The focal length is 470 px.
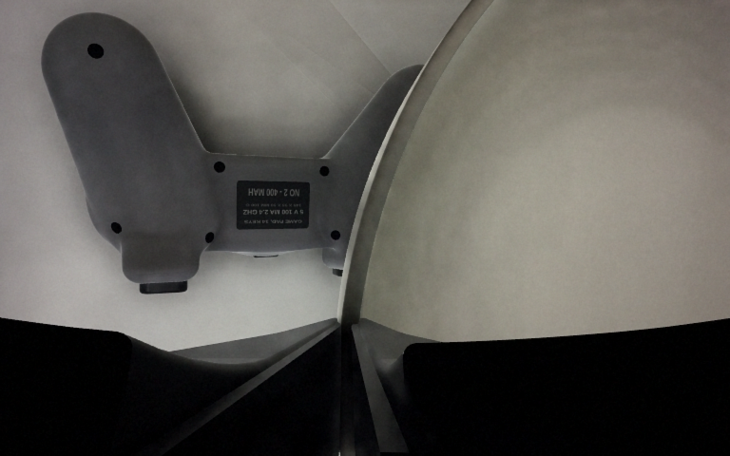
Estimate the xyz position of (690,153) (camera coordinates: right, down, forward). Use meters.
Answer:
(0.109, -0.025, 0.159)

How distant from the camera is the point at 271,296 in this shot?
0.722 feet

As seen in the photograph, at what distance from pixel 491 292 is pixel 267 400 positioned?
0.119 metres

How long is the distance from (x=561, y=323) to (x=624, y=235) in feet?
0.118

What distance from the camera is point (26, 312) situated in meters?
0.180

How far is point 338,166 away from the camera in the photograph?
0.196 metres

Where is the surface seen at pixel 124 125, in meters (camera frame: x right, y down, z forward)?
(-0.076, -0.032, 0.150)

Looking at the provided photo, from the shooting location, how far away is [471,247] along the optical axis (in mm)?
137

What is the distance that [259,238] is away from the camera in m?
0.188

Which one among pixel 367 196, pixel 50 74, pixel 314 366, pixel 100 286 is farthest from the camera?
pixel 100 286

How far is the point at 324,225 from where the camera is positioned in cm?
19.7

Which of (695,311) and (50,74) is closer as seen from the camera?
(50,74)

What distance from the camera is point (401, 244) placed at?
4.96 inches

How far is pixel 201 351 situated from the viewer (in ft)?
0.130

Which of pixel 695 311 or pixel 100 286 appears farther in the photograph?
pixel 100 286

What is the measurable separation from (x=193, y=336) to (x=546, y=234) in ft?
0.497

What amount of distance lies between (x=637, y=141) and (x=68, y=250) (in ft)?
0.683

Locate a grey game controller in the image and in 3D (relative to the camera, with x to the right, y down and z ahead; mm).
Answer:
[163,163], at (-68, -22, 160)
